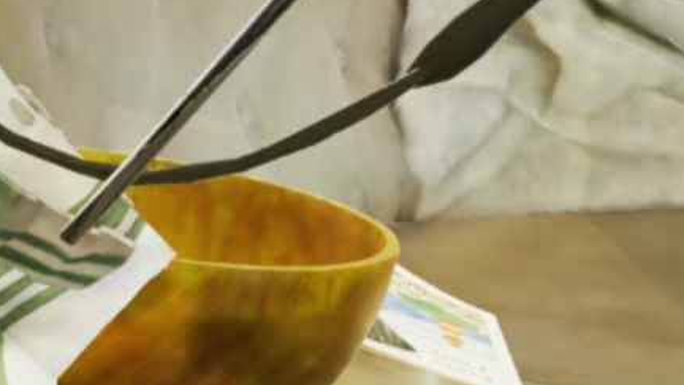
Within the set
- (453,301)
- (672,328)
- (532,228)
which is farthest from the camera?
(532,228)

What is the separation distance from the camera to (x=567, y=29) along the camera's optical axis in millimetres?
2198

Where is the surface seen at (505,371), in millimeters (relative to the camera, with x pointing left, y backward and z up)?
(-97, -1644, -106)

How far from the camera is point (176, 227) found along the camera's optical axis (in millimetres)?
1631

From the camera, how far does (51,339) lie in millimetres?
1094

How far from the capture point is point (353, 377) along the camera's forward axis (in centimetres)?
158.3

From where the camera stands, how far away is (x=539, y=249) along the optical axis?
6.627 ft

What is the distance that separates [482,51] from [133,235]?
33.8cm

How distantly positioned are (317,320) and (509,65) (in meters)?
0.771

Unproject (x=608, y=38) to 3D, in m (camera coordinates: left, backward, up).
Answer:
(-0.211, -2.203, 0.122)

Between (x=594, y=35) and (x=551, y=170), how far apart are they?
0.460ft

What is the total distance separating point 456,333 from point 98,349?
14.27 inches

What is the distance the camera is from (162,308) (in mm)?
1373

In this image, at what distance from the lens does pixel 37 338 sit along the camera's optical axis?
1.090 m

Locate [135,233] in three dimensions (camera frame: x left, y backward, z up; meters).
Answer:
(0.082, -1.101, -0.016)

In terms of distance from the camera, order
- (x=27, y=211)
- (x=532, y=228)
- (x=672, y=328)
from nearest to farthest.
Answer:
1. (x=27, y=211)
2. (x=672, y=328)
3. (x=532, y=228)

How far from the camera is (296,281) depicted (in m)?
1.396

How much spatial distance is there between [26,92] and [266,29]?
49.9 centimetres

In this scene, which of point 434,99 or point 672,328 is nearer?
point 672,328

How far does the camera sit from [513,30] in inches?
85.88

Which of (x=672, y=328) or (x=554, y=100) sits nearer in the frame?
(x=672, y=328)

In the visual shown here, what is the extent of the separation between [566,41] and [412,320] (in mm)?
560

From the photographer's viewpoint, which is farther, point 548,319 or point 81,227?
point 548,319
